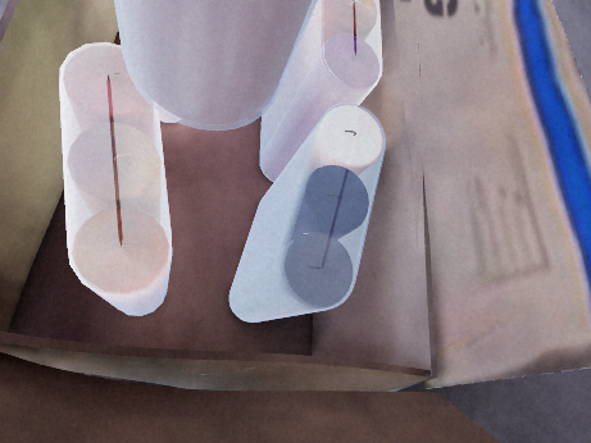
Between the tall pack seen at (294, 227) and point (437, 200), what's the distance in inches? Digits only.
3.6
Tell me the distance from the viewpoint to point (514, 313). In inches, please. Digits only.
7.9
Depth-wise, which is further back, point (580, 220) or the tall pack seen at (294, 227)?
tall pack seen at (294, 227)
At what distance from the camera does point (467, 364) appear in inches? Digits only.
8.3
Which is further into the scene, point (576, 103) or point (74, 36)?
point (74, 36)
